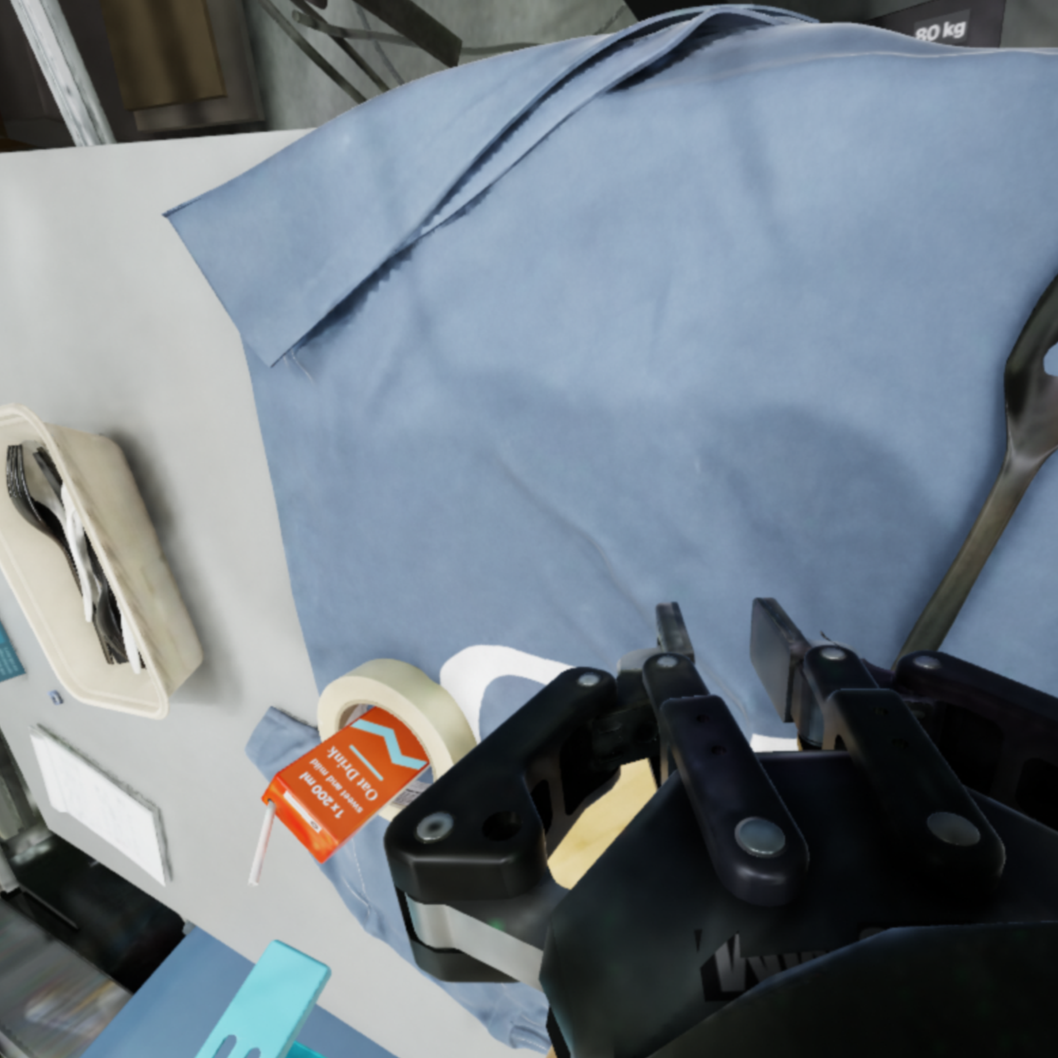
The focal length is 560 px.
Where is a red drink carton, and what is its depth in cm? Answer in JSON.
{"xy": [304, 799], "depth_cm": 28.9}
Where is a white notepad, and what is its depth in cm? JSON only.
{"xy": [71, 769], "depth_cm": 64.3}
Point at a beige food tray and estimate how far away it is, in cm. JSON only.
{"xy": [155, 613], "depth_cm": 39.7}
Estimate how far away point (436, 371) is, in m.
0.259
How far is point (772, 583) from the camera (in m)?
0.231
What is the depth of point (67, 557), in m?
0.428
